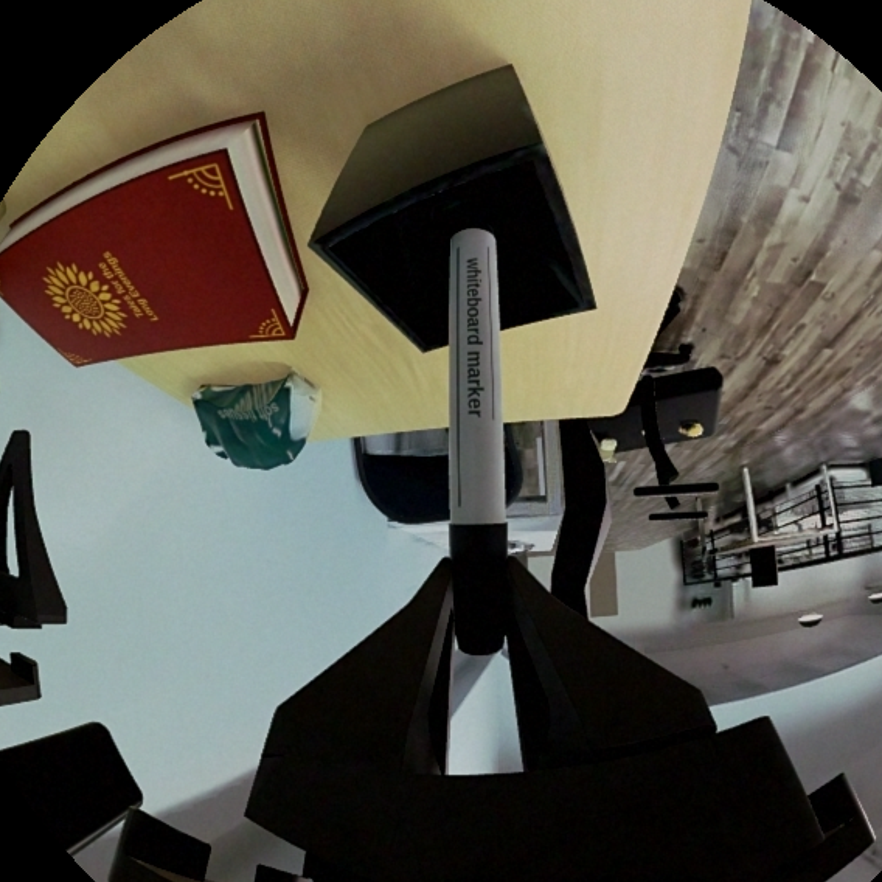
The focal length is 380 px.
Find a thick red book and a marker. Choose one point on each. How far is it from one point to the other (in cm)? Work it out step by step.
Thick red book: pixel (171, 233), depth ≈ 13.9 cm
Marker: pixel (485, 530), depth ≈ 10.3 cm
Gap across the image ≈ 24.4 cm
Depth gap = 13.9 - 10.3 = 3.6 cm
Straight-line distance = sqrt(gap across the image^2 + depth gap^2) = sqrt(24.4^2 + 3.6^2) = 24.7 cm
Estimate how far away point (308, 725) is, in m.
0.038
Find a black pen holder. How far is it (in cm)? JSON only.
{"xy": [474, 120], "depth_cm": 9.9}
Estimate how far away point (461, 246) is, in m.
0.111
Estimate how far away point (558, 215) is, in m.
0.107
